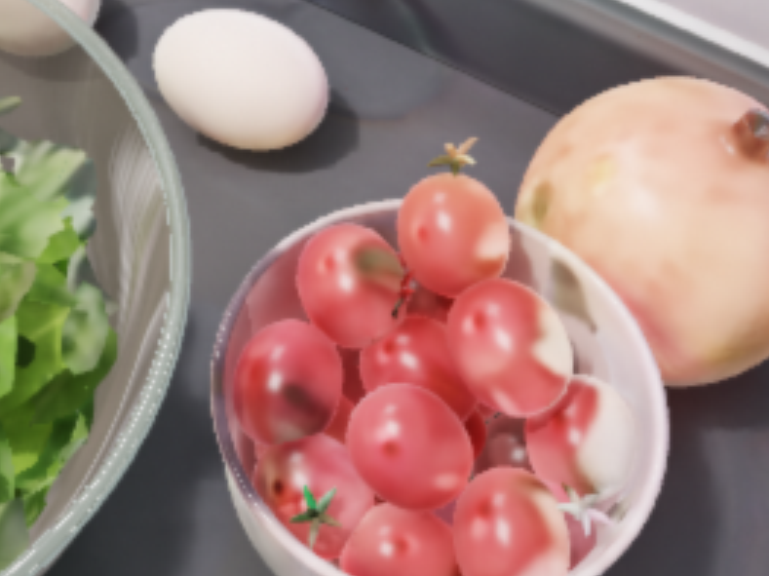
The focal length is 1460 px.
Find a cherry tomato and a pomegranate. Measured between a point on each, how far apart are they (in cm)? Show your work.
Cherry tomato: pixel (355, 296), depth ≈ 36.4 cm
Pomegranate: pixel (694, 255), depth ≈ 37.8 cm
Offset in the image plane ≈ 8.9 cm
Depth offset = 37.8 - 36.4 = 1.4 cm
Straight-line distance = sqrt(offset in the image plane^2 + depth offset^2) = sqrt(8.9^2 + 1.4^2) = 9.0 cm
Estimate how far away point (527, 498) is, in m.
0.340
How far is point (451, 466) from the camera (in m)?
0.347
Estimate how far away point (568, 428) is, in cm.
36.0
